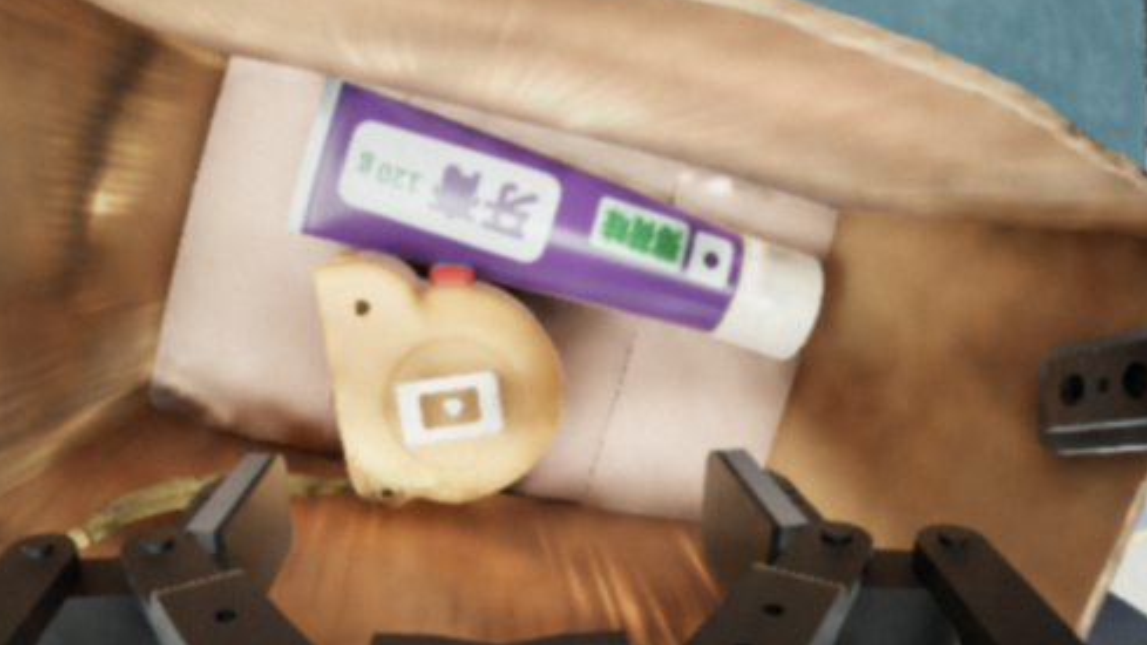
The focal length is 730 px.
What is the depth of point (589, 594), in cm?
18.3
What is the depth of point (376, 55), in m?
0.142
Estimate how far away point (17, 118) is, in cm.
12.3
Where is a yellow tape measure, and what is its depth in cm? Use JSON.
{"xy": [432, 369], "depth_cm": 19.9}
